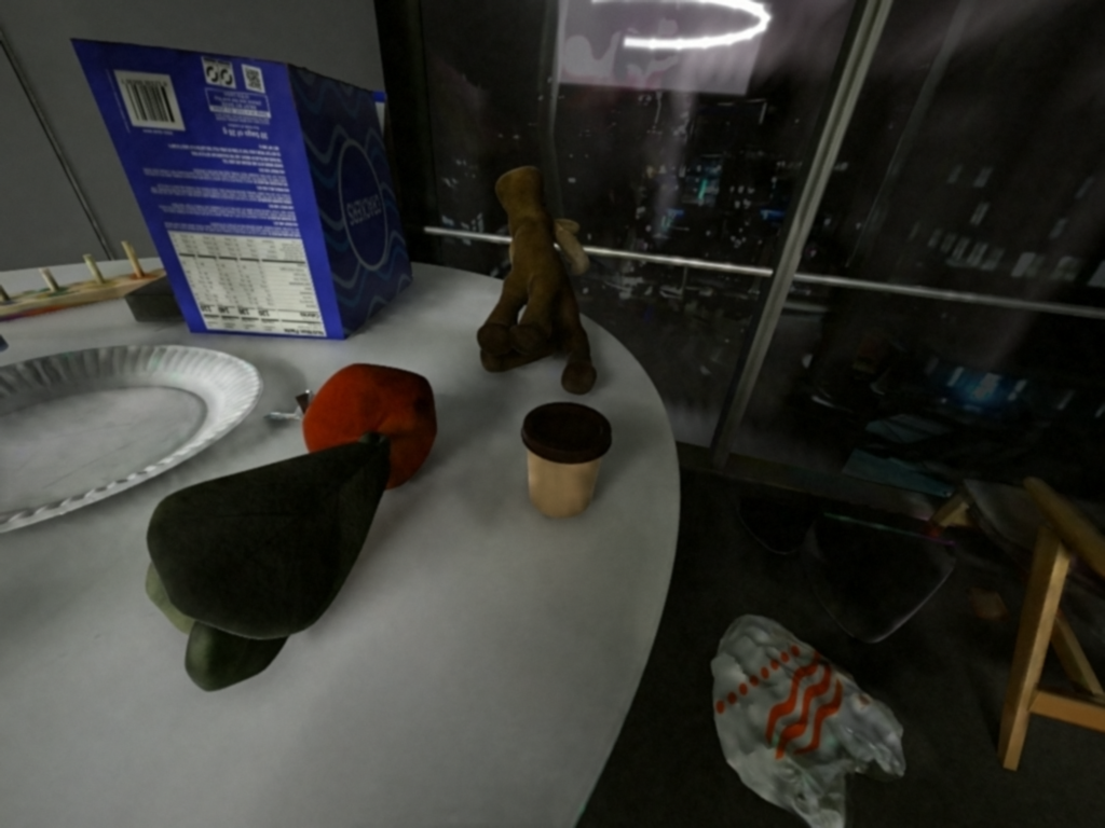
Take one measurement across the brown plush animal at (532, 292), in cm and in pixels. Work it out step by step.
True size ≈ 18.1 cm
Opposite edges: (525, 166), (537, 361)
Size in the image = √((537 - 525)² + (361 - 166)²) = 195 px
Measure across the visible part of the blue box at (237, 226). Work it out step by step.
True size ≈ 24.2 cm
Opposite edges: (232, 335), (246, 57)
Size in the image = √((246 - 232)² + (335 - 57)²) = 278 px
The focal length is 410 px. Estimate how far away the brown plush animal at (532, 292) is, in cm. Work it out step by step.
Depth = focal length × true size / size in the image = 410 × 18.1 / 195 = 38.1 cm
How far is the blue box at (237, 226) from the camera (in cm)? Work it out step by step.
Depth = focal length × true size / size in the image = 410 × 24.2 / 278 = 35.7 cm
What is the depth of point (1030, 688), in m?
1.031
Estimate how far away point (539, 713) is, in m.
0.163
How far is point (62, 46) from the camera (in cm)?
72.2
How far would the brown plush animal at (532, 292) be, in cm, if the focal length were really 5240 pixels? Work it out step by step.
Depth = focal length × true size / size in the image = 5240 × 18.1 / 195 = 486.4 cm
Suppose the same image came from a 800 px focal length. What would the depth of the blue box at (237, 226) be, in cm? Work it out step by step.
Depth = focal length × true size / size in the image = 800 × 24.2 / 278 = 69.6 cm
